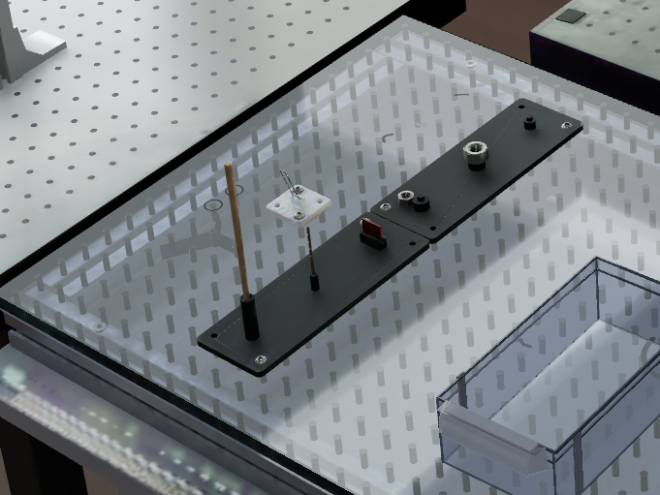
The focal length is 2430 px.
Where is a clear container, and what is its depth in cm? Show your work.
Location: (527, 404)
Endpoints: (518, 324), (633, 441)
Span in the image = √((633 − 518)² + (441 − 324)²) = 164 px
Actual span ≈ 11.8 cm
Distance = focal length × actual span / span in the image = 2430 × 11.8 / 164 = 174.8 cm
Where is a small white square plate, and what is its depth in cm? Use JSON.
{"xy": [286, 209], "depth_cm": 198.2}
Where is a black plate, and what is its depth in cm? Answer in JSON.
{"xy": [460, 185], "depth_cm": 199.0}
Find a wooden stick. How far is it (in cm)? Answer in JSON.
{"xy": [239, 255], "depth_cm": 179.7}
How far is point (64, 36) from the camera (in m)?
2.247
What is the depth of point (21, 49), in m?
2.186
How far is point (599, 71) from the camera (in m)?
2.130
